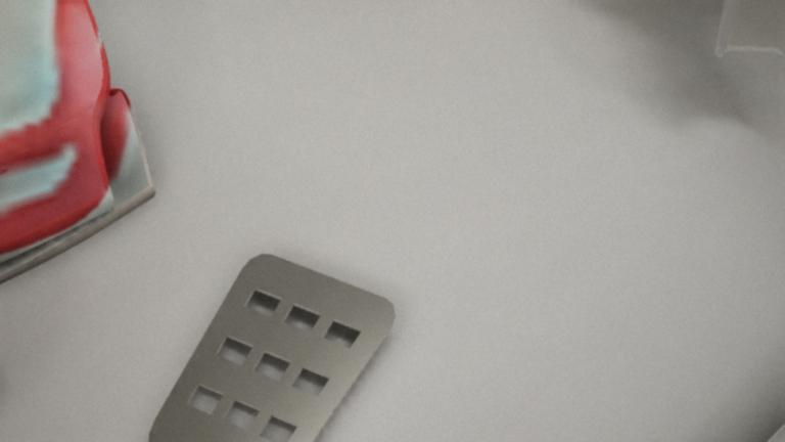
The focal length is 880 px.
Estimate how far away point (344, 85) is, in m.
0.216
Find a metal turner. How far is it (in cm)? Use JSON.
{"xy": [301, 282], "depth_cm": 17.1}
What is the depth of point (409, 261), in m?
0.184
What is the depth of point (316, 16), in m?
0.231
